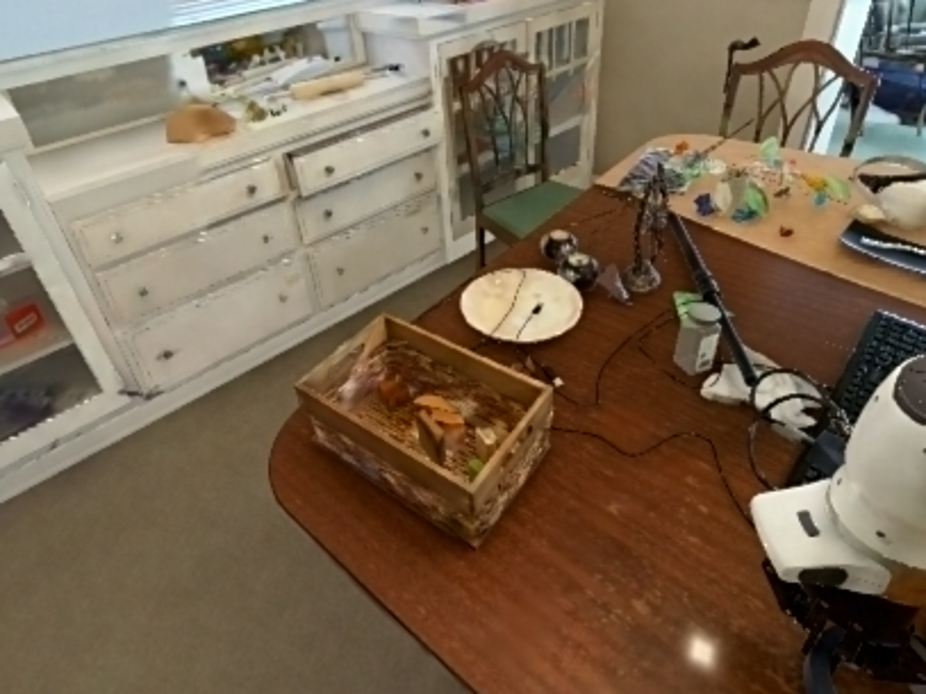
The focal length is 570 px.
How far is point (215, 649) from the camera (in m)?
1.341
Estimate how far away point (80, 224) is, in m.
1.624
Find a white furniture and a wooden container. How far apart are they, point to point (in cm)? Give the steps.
White furniture: at (360, 246), depth ≈ 231.2 cm
Wooden container: at (365, 442), depth ≈ 73.5 cm
Gap in the image plane ≈ 35.6 cm
Depth gap = 231.2 - 73.5 = 157.7 cm
Straight-line distance = sqrt(gap in the image plane^2 + depth gap^2) = sqrt(35.6^2 + 157.7^2) = 161.7 cm
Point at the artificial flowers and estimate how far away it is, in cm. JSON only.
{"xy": [738, 176], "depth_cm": 131.4}
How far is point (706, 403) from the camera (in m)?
0.848
